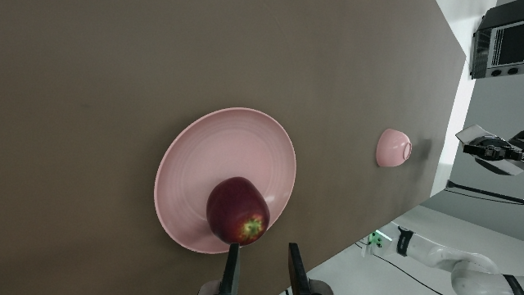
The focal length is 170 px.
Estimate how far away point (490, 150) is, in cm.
49.1
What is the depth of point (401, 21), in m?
0.441
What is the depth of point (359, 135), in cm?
42.6
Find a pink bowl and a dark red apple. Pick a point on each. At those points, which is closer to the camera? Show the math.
Pink bowl: pixel (389, 147), depth ≈ 46.8 cm
Dark red apple: pixel (237, 216), depth ≈ 16.7 cm
Depths: 16.7 < 46.8
Closer: dark red apple
